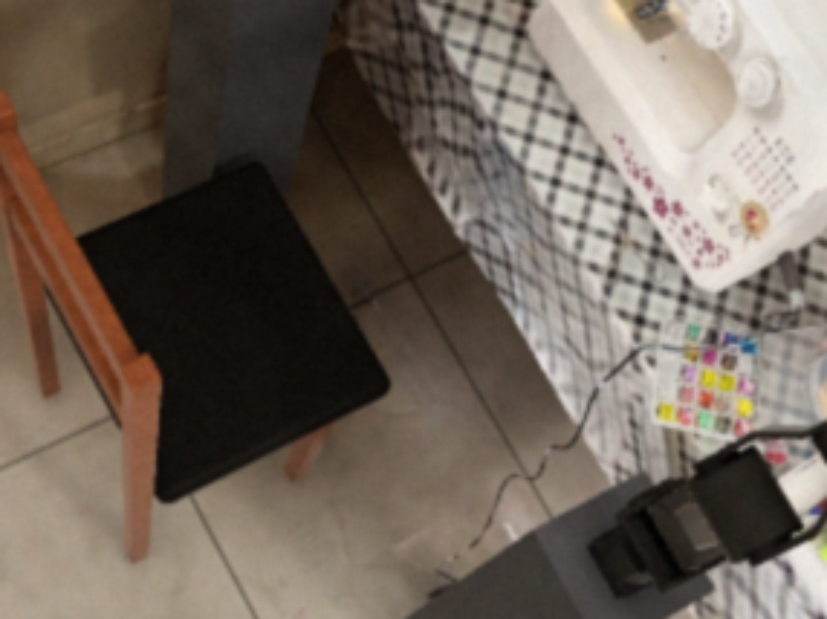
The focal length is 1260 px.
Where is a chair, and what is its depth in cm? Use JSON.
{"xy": [192, 394], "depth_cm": 158.8}
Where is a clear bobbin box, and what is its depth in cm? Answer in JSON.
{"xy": [802, 357], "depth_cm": 129.5}
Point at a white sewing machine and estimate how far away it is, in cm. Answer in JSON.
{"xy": [793, 120], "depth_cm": 114.1}
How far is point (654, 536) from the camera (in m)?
1.19
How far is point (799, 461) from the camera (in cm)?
132.3
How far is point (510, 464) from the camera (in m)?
2.08
